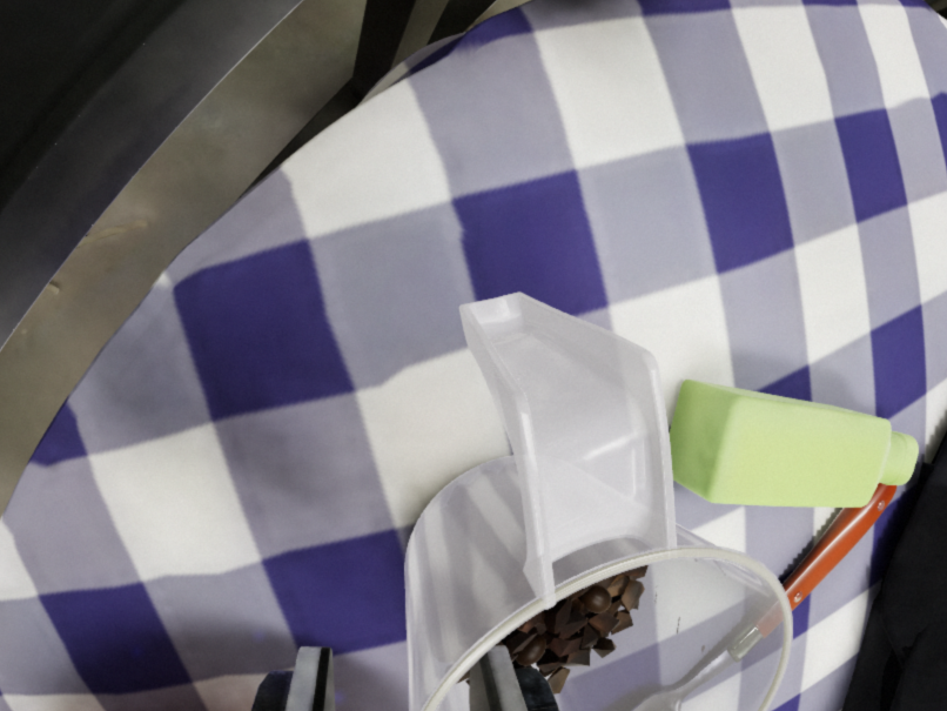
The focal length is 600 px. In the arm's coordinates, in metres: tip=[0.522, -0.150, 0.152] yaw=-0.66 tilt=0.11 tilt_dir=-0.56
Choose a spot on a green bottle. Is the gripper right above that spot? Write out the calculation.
Green bottle: pixel (723, 449)
Where the gripper would land: (377, 555)
Error right in the picture: about 0.094 m
Error up in the picture: about 0.037 m
Picture right, in the arm's axes = (cos(yaw), sin(yaw)) = (cos(-0.66), sin(-0.66)) = (0.790, -0.613)
Picture up, in the arm's axes = (-sin(yaw), cos(yaw)) = (0.613, 0.790)
Move = error right * picture right + error up * picture up = 0.094 * (0.790, -0.613) + 0.037 * (0.613, 0.790) = (0.097, -0.028) m
Target = tip + move = (0.522, -0.150) + (0.097, -0.028) = (0.619, -0.178) m
Length of the move = sqrt(0.097^2 + (-0.028)^2) = 0.101 m
Lined up (within 0.02 m)? 0.101 >= 0.02, so no
